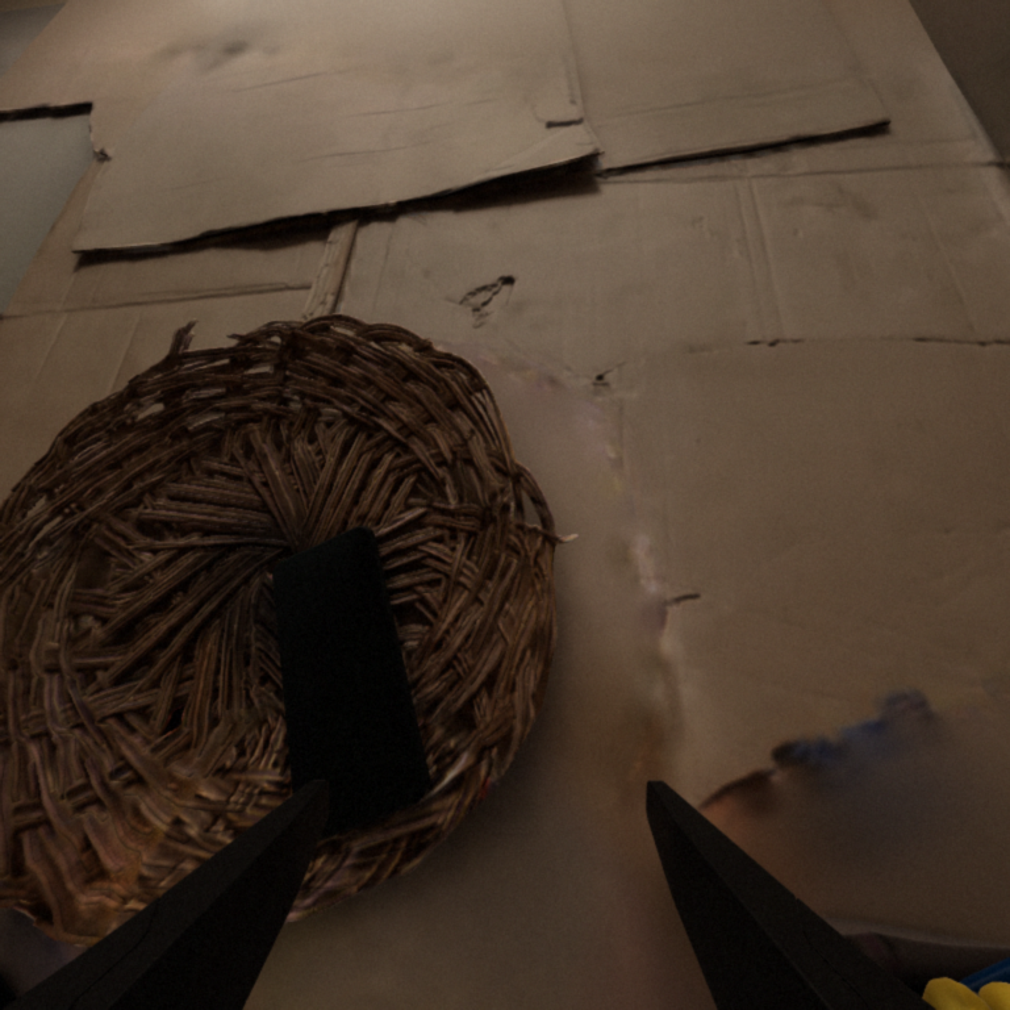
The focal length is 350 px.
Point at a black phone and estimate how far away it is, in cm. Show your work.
Position in the image: (372, 775)
Edge pixels: (307, 549), (369, 821)
Apparent size = √((369 − 307)² + (821 − 549)²) = 279 px
Real size ≈ 16.9 cm
Depth = focal length × real size ÷ apparent size = 350 × 16.9 ÷ 279 = 21.2 cm
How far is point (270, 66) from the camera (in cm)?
50.9
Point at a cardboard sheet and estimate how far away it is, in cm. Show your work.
Position in the image: (374, 71)
Edge pixels: (118, 139), (574, 59)
Apparent size = √((574 − 118)² + (139 − 59)²) = 463 px
Real size ≈ 63.0 cm
Depth = focal length × real size ÷ apparent size = 350 × 63.0 ÷ 463 = 47.6 cm
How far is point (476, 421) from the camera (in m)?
0.247
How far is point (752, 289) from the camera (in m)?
0.318
